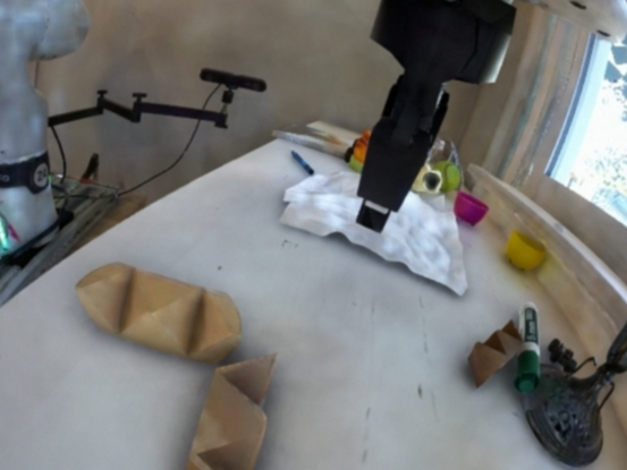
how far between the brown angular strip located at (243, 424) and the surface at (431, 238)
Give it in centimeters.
28.3
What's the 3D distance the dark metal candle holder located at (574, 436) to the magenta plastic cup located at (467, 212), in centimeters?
35.9
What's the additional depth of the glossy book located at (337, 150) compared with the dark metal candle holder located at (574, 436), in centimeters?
42.3
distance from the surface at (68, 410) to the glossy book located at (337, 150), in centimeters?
52.2
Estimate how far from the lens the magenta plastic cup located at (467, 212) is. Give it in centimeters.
42.0
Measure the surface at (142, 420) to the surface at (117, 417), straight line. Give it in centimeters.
1.0
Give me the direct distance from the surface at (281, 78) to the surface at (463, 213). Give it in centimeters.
77.8
